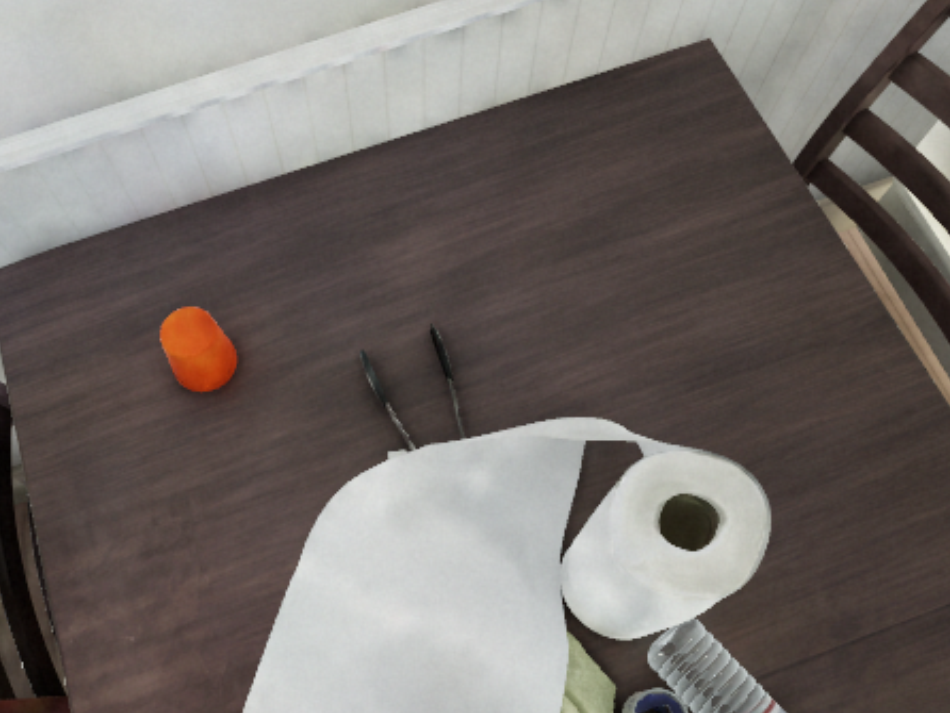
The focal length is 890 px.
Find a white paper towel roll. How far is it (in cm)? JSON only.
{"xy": [422, 637], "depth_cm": 81.5}
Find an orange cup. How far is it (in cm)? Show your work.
Position in the image: (209, 369)
Endpoints: (170, 367), (222, 332)
Span in the image = sqrt((222 - 170)^2 + (367 - 332)^2) = 63 px
Actual span: about 7.3 cm
Depth = focal length * actual span / span in the image = 890 * 7.3 / 63 = 103.1 cm
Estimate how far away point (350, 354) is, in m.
1.036
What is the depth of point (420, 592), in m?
0.825
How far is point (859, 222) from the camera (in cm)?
123.1
